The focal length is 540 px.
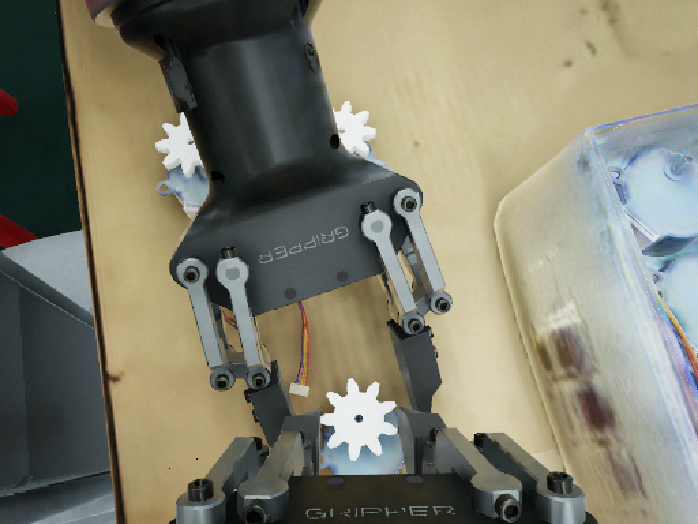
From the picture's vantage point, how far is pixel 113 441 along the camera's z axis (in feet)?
0.81

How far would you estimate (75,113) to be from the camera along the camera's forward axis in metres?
0.29

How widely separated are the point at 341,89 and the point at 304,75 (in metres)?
0.14

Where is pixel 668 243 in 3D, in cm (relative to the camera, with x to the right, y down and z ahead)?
(11.8, -0.7, 19.8)

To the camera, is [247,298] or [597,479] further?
[597,479]

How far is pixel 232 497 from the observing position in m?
0.13

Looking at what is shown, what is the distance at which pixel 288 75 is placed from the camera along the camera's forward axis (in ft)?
0.53

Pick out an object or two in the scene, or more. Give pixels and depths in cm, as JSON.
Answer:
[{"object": "multicoloured cable", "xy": [304, 336], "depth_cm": 25.6}]

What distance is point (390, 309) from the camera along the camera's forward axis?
0.22 m

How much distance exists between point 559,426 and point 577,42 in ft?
0.71

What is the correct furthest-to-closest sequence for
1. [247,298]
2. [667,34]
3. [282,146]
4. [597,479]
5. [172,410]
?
[667,34]
[172,410]
[597,479]
[247,298]
[282,146]

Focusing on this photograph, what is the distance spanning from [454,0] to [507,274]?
0.17 m

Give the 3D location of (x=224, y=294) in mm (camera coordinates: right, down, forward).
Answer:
(-44, 11, 189)

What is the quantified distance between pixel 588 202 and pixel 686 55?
181mm

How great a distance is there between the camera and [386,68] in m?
0.30

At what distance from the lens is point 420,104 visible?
29.9 cm

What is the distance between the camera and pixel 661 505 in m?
0.19

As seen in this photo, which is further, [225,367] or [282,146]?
[225,367]
